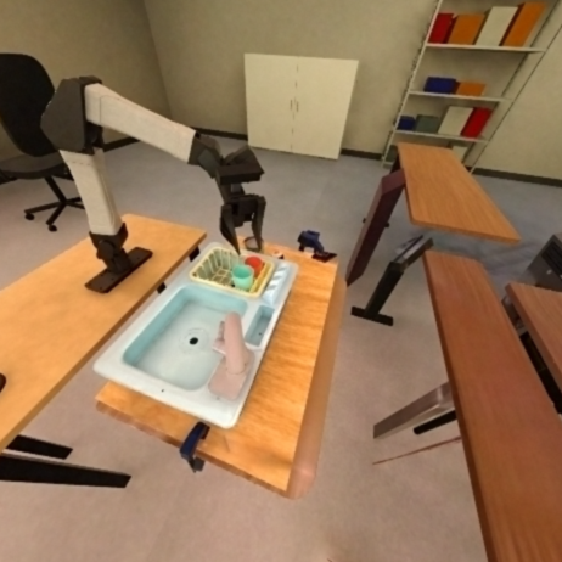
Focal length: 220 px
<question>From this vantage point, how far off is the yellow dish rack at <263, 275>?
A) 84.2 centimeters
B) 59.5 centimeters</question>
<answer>B)</answer>
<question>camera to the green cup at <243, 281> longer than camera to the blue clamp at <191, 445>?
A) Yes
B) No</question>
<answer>A)</answer>
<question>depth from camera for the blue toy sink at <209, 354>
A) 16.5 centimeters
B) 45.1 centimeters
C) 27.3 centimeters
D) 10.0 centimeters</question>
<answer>B)</answer>
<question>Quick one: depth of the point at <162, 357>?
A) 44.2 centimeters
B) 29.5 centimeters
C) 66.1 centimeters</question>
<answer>A)</answer>
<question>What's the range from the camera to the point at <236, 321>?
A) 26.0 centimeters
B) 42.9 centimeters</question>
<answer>A)</answer>
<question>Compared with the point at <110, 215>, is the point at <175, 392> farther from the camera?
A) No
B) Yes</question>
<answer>A)</answer>
